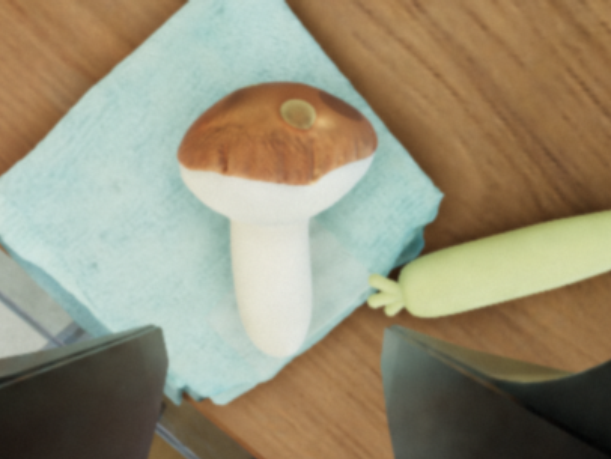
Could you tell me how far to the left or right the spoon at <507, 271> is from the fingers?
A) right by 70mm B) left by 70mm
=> A) right by 70mm
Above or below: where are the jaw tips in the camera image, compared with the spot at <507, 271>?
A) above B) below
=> B) below
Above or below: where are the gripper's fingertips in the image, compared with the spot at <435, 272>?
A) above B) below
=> B) below
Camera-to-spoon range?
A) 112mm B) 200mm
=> B) 200mm
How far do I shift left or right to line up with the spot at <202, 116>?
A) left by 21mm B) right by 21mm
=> A) left by 21mm
